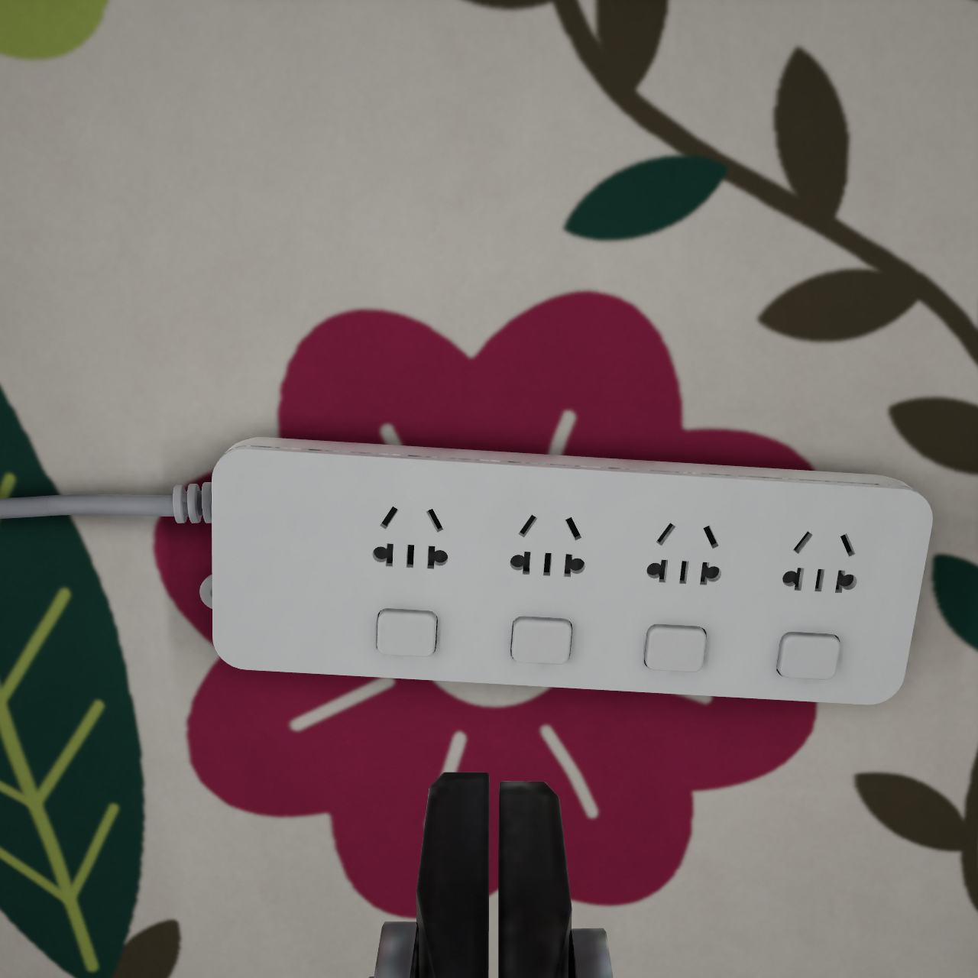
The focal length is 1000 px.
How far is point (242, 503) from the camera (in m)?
0.301
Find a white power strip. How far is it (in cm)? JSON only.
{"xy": [532, 612], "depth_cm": 31.1}
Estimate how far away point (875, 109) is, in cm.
30.1
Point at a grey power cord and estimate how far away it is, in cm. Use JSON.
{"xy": [122, 504], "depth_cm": 31.8}
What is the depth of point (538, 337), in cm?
31.7
